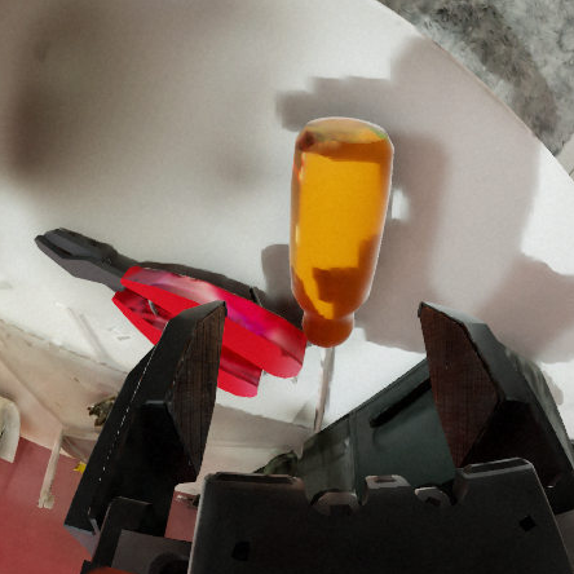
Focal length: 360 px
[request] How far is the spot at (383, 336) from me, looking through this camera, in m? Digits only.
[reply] 0.169
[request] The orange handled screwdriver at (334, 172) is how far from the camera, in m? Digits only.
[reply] 0.084
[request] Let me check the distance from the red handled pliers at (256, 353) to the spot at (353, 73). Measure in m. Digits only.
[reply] 0.109
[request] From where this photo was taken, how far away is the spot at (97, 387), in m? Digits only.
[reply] 0.213
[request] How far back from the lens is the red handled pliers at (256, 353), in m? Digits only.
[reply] 0.143
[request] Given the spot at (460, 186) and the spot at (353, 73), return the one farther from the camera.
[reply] spot at (460, 186)
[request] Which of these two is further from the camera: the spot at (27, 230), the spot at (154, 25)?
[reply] spot at (27, 230)
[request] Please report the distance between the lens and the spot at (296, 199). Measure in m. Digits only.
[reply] 0.096
